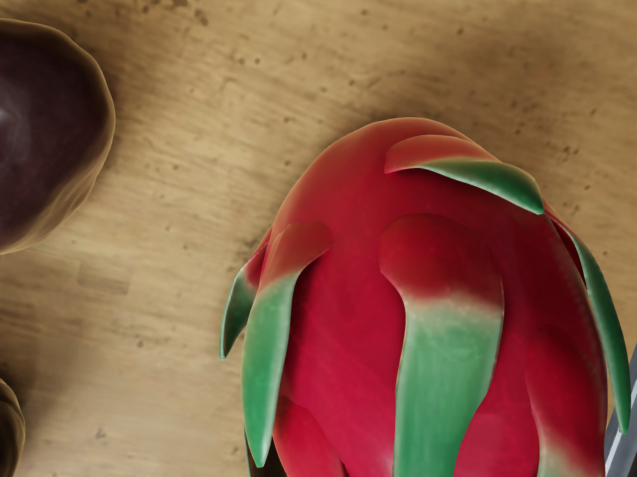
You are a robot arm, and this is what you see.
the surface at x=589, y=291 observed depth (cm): 18
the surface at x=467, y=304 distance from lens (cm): 16
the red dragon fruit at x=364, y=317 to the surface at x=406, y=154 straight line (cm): 4
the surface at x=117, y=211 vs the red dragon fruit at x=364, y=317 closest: red dragon fruit at x=364, y=317
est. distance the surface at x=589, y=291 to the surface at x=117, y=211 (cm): 14
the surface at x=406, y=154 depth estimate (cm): 19
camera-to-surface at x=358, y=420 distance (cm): 16
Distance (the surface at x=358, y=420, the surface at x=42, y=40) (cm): 11
